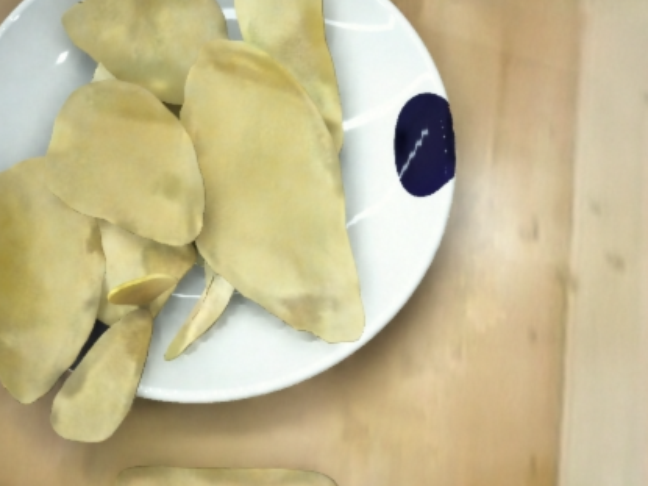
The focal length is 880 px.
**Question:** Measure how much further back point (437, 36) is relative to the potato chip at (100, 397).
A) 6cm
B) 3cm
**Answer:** A) 6cm

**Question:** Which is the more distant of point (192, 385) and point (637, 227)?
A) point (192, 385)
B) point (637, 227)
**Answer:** B) point (637, 227)

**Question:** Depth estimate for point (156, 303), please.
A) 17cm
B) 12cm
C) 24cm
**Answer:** C) 24cm

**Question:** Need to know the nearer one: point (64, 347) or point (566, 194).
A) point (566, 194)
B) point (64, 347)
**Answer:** B) point (64, 347)

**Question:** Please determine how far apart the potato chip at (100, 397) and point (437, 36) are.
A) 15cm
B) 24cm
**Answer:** A) 15cm

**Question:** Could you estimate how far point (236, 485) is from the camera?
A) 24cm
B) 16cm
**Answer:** A) 24cm

